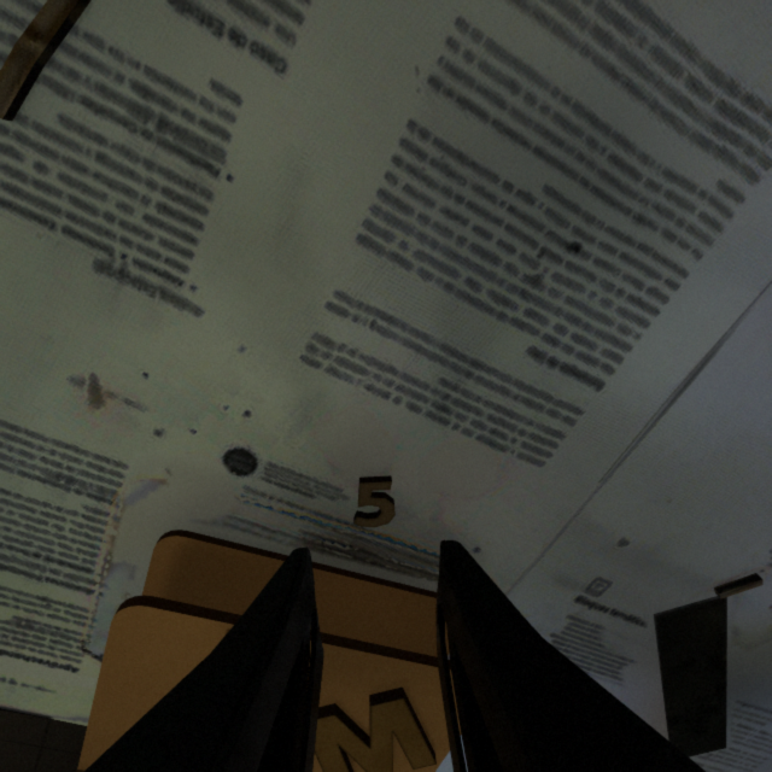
In the plane normal to the approach direction, the tool must move to align with the dark grey rectangular plate @ [694, 731] by 0.131 m to the right and 0.128 m down.
In the plane normal to the approach direction, the tool must move to align with the wooden offcut @ [56, 12] by 0.052 m to the left and 0.103 m up.
In the plane normal to the approach direction, the tool must move to align with pixel [620, 432] by 0.068 m to the right and 0.016 m up.
In the plane normal to the approach direction, the tool must move to align with pixel [268, 60] by 0.018 m to the left and 0.097 m up.
In the plane normal to the approach direction, the tool must move to align with pixel [567, 222] by 0.044 m to the right and 0.069 m up.
